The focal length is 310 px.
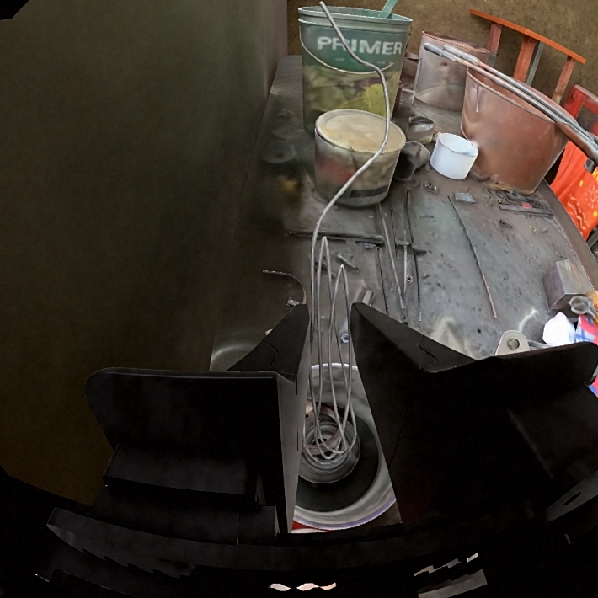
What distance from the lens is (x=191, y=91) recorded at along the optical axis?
0.299m

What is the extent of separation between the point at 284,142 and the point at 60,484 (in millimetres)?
536

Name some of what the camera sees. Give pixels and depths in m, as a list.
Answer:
- white plastic cup (445, 157): 0.417 m
- bent silver wire (312, 284): 0.109 m
- orange handled pliers (596, 301): 0.244 m

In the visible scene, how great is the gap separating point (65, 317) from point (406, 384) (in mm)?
203

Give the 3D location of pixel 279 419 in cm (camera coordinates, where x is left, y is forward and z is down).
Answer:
(0.2, 3.9, 1.6)

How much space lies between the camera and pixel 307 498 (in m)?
0.189

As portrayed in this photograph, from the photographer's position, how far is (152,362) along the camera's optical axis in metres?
0.297

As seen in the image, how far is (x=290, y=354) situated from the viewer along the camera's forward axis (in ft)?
0.225

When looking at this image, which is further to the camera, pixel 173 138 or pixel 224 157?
pixel 224 157

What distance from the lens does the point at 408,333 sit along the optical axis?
0.257ft

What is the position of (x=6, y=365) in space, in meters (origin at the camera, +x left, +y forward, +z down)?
(0.157, 0.114, 0.037)

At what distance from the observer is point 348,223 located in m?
0.373

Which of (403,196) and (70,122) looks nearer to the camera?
(70,122)

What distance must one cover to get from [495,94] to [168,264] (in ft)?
1.620

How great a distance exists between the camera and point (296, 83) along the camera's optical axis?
665 millimetres

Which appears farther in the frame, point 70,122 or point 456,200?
point 456,200

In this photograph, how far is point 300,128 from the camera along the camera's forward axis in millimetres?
514

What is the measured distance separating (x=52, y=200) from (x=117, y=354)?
0.140 meters
